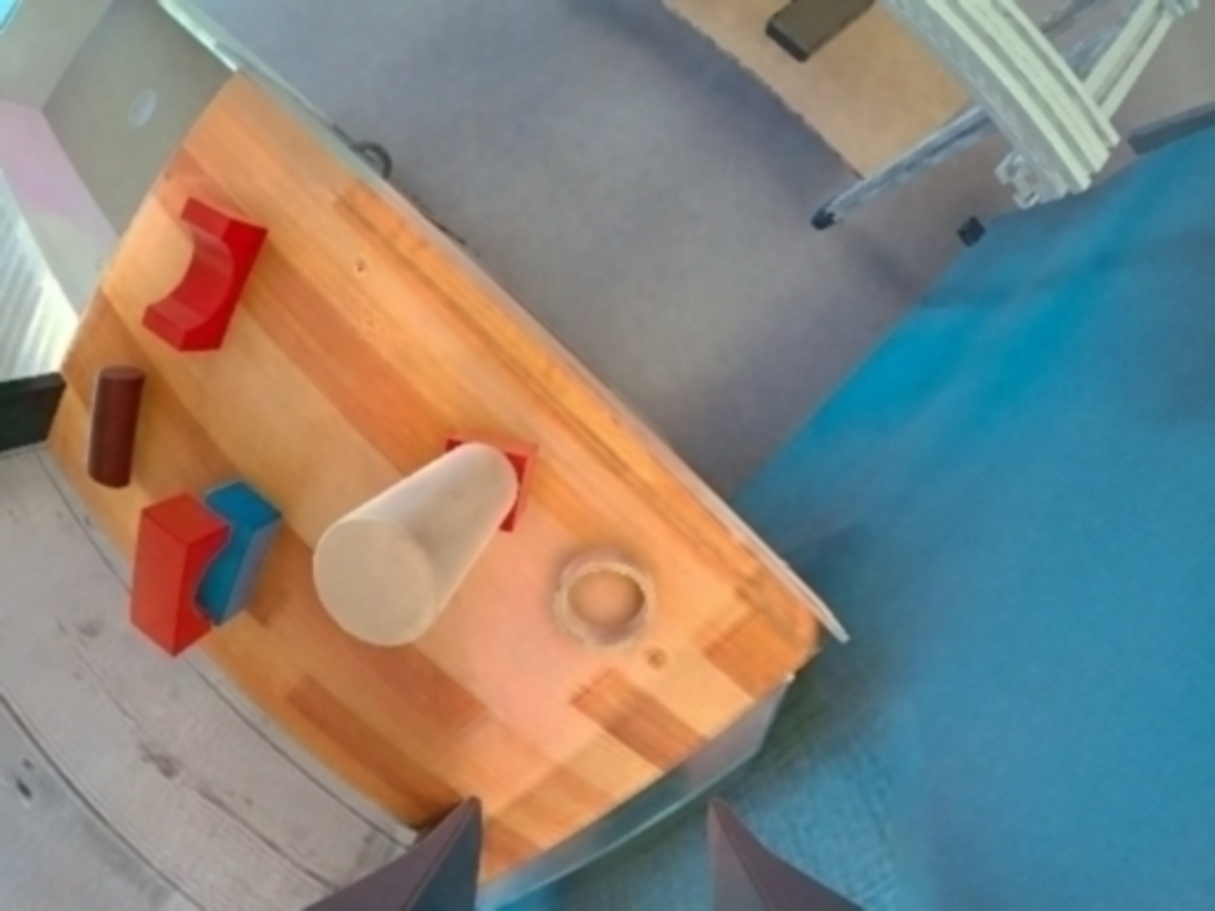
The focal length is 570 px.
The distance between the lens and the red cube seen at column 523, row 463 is 192 mm.
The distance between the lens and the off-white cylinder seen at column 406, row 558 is 104 mm.
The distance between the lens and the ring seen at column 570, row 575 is 215 mm.
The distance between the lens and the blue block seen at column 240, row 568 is 210 mm.
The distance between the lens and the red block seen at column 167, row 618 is 179 mm.
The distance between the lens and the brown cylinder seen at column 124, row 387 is 201 mm.
